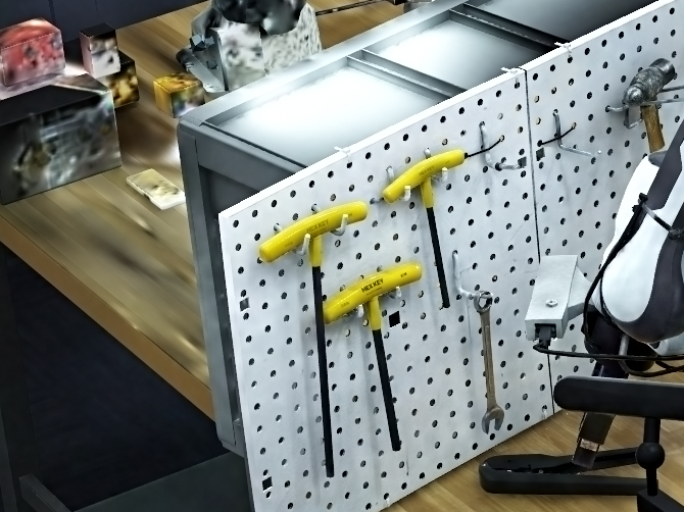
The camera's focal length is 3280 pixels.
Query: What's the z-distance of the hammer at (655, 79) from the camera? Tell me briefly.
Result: The depth of the hammer at (655, 79) is 3.42 m.
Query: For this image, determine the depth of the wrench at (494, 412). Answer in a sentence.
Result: Relative to the camera, the wrench at (494, 412) sits at a depth of 3.40 m.
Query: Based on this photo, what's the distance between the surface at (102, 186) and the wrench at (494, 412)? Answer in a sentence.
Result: The direct distance between the surface at (102, 186) and the wrench at (494, 412) works out to 0.89 m.
